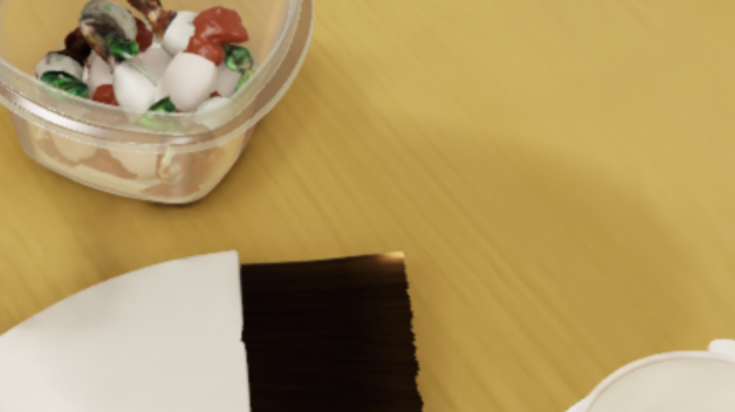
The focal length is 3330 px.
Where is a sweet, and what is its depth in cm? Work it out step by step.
Position in the image: (211, 27)
Edges: (171, 100), (235, 9)
Apparent size = √((235 − 171)² + (100 − 9)²) = 111 px
Actual size ≈ 4.4 cm
Distance from the camera = focal length × actual size / apparent size = 3330 × 4.4 / 111 = 132.0 cm
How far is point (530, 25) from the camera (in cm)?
130.8
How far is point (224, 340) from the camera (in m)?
1.174
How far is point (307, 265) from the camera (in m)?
1.200
